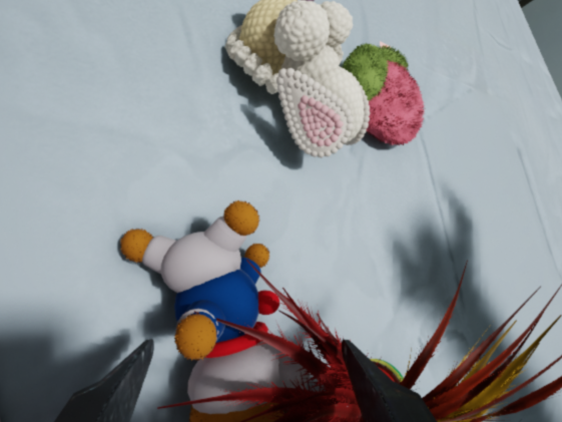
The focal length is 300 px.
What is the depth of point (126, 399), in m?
0.096
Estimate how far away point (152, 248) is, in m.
0.147
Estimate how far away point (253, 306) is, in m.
0.139
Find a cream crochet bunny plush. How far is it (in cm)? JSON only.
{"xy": [322, 121], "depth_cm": 18.9}
